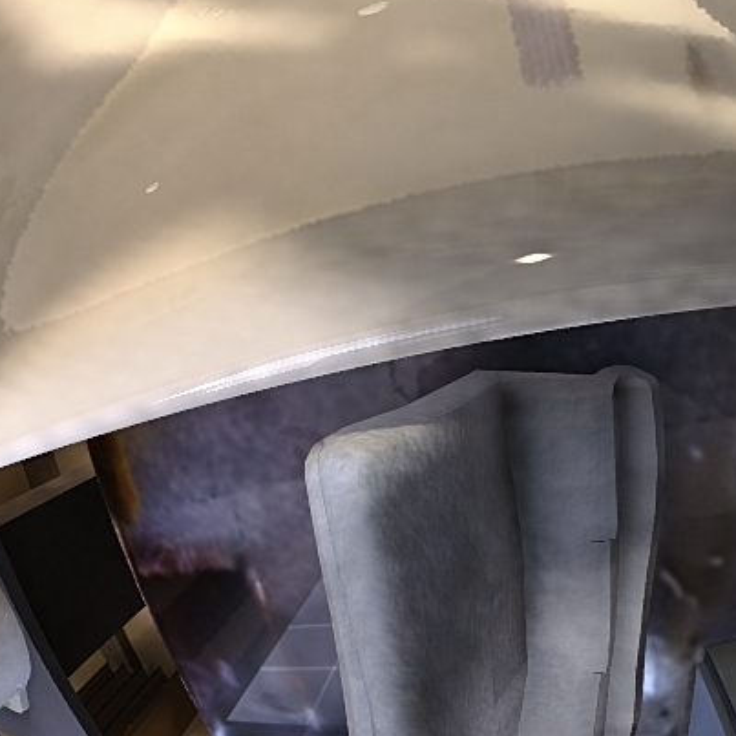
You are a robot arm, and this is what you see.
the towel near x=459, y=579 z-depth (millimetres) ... 115
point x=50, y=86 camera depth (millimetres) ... 122
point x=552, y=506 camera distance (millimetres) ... 137
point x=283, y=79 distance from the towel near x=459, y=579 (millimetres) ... 118
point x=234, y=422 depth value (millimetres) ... 218
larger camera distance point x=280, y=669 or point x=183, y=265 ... point x=280, y=669
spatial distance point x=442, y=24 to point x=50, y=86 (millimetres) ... 113
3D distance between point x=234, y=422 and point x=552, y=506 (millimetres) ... 137
